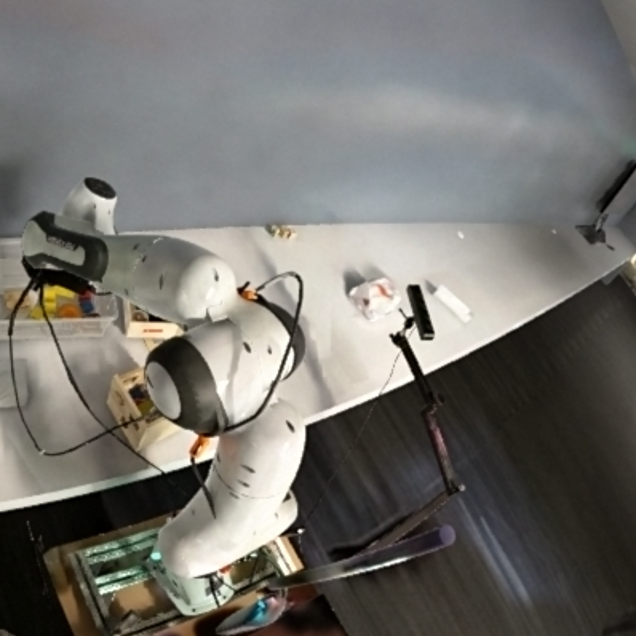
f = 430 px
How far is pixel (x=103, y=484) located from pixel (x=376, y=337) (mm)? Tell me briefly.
About 1041mm, straight-line.
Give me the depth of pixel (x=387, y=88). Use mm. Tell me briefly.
Looks like 1363mm.
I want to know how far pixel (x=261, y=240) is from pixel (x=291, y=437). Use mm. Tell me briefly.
They're about 1201mm apart.
